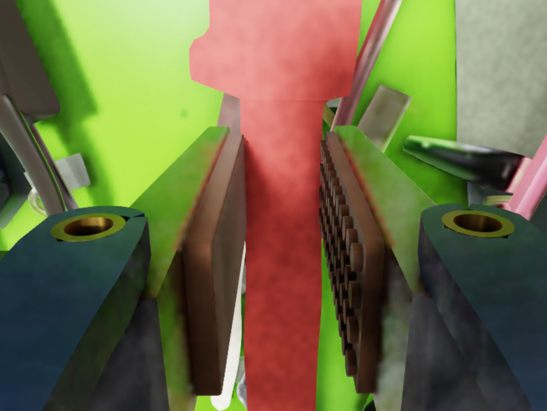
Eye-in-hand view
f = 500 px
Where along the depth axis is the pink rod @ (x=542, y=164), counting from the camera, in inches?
4.7 in
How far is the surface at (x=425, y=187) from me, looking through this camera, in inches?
6.0 in
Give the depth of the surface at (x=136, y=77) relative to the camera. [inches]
5.6 in
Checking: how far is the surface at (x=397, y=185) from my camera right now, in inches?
2.6 in
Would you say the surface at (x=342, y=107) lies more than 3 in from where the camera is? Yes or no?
yes
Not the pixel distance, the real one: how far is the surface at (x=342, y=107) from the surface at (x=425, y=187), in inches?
1.6 in
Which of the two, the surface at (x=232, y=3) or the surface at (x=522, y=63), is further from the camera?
the surface at (x=522, y=63)
